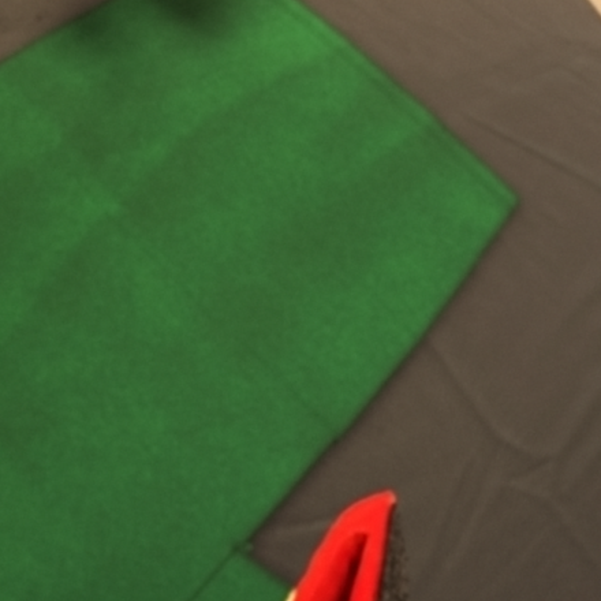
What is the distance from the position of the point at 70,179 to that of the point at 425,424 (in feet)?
0.824

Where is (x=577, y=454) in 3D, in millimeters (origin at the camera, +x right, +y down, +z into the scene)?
(185, 106, 382)

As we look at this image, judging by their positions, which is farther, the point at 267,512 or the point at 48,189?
the point at 48,189

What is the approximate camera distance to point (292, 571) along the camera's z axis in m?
0.306

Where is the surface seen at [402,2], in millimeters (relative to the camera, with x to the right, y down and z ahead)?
(75, -252, 478)

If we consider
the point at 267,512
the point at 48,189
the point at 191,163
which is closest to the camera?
the point at 267,512

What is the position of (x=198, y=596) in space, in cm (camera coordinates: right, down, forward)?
(-5.6, 14.4, 28.3)

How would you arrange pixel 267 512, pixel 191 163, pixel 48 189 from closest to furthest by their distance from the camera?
pixel 267 512, pixel 48 189, pixel 191 163

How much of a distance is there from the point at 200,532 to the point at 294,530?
5.1 centimetres

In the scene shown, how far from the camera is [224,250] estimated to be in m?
0.351

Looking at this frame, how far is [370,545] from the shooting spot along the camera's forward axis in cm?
7.9

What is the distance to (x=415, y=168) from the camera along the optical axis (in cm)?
41.3

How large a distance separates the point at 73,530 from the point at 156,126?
23.0 cm

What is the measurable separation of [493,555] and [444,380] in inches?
4.45

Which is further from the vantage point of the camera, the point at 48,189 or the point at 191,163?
the point at 191,163

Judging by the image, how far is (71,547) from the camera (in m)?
0.274

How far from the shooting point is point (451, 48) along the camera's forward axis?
0.477 metres

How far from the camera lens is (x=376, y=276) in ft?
1.231

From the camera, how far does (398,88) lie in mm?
434

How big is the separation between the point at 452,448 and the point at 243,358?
0.447 ft

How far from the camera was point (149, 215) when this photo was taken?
1.130ft

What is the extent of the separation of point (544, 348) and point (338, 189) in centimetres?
17.8
